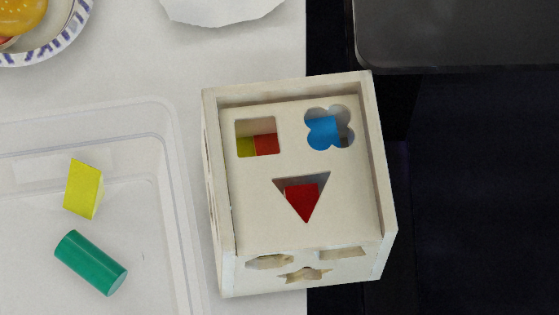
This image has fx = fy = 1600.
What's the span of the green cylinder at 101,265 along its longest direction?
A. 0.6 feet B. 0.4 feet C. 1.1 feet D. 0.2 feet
D

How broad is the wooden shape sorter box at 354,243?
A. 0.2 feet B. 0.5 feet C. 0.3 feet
B

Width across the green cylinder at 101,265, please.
0.1 feet

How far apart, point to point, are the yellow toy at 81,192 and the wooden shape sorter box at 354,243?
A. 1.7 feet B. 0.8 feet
B

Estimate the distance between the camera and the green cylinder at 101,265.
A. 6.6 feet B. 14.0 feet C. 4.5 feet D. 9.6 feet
C

